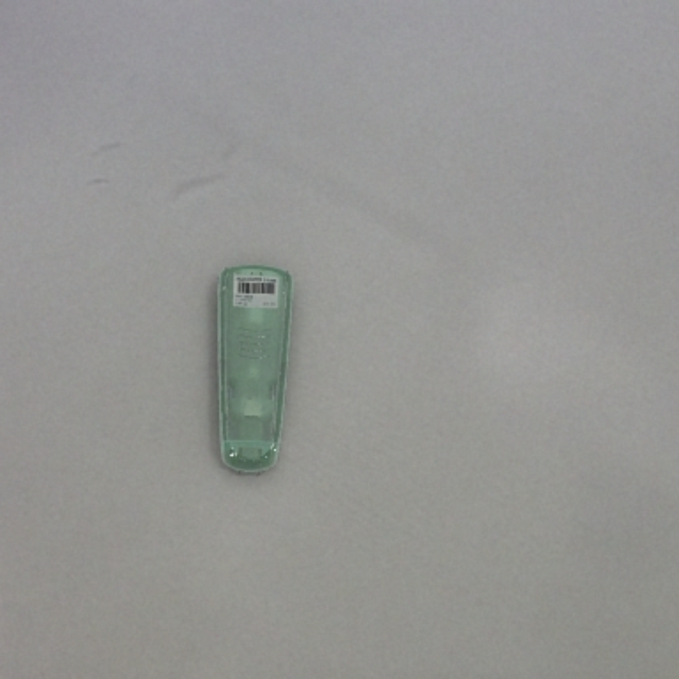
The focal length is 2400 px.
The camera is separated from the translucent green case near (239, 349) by 89 centimetres.
